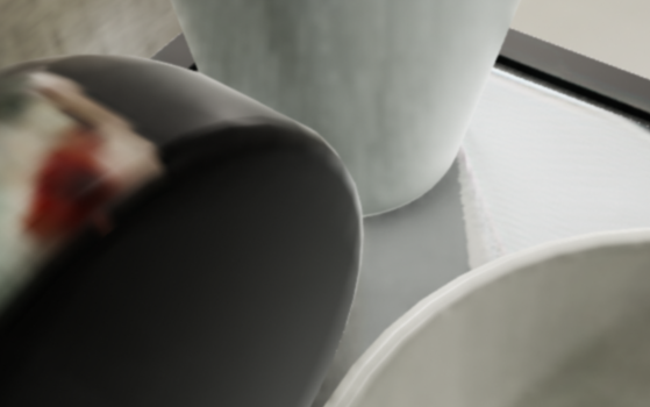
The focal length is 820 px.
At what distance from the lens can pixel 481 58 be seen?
0.581 ft

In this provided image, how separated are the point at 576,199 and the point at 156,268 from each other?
144 millimetres

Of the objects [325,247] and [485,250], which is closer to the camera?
[325,247]

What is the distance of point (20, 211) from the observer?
0.285ft

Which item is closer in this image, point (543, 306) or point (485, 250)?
point (543, 306)

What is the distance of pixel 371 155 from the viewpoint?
0.613 ft

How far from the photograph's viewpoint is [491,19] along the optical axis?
0.17 metres

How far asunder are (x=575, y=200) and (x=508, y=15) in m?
0.06

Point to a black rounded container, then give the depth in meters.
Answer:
(120, 240), 0.091 meters

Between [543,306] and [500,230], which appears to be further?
[500,230]

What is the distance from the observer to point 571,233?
207 mm

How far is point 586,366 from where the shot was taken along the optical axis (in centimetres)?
11.8

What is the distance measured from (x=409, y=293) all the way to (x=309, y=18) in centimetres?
7.6

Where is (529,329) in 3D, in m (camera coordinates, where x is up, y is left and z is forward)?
(-0.017, -0.028, 0.110)

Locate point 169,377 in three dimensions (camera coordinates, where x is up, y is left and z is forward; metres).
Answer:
(-0.025, 0.022, 0.113)

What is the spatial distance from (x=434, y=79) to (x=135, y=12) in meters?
0.32

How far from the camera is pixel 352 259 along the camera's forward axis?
0.15 m

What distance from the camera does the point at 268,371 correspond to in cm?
14.0
